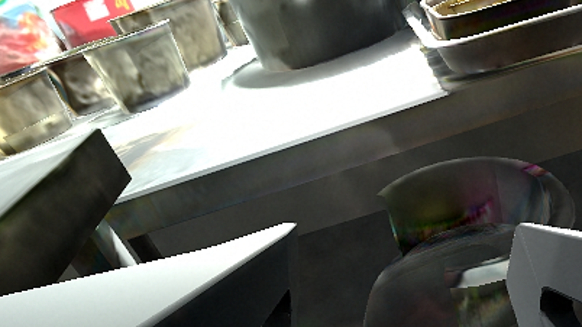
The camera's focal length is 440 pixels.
In a straight line, how far is the point at (x=64, y=158) from the fingertips? Reply in plain English.
Answer:
Around 26.0 cm, I'd say.
How far are the tips of the gripper jaws from the point at (x=490, y=3)? Reply in plain English.
Answer:
Estimated at 41.0 cm.
